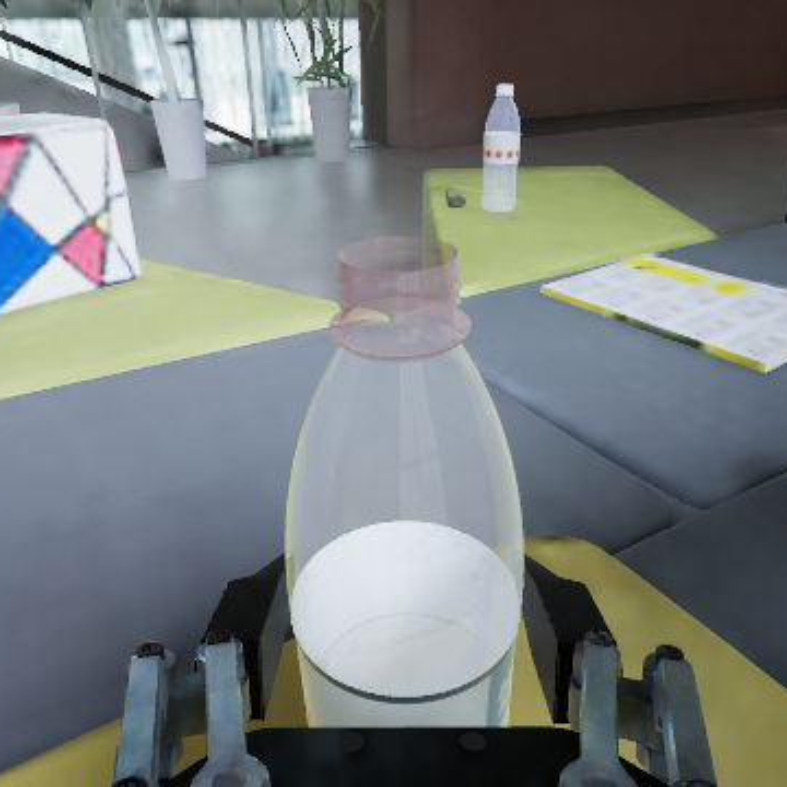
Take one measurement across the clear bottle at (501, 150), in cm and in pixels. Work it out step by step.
Physical size ≈ 20.1 cm
Opposite edges: (499, 211), (503, 94)
Apparent size = √((503 − 499)² + (211 − 94)²) = 117 px
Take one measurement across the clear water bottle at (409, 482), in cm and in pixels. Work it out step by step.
Physical size ≈ 5.4 cm
Opposite edges: (290, 482), (515, 482)
Apparent size = 515 − 290 = 225 px
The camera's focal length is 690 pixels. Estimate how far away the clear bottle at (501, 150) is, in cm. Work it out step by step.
Distance = focal length × physical size ÷ apparent size = 690 × 20.1 ÷ 117 = 118.5 cm
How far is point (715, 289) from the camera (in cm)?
87.9
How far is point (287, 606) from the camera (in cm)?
18.6
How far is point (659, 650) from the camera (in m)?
0.136
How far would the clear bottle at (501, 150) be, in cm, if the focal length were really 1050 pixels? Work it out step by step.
Distance = focal length × physical size ÷ apparent size = 1050 × 20.1 ÷ 117 = 180.4 cm
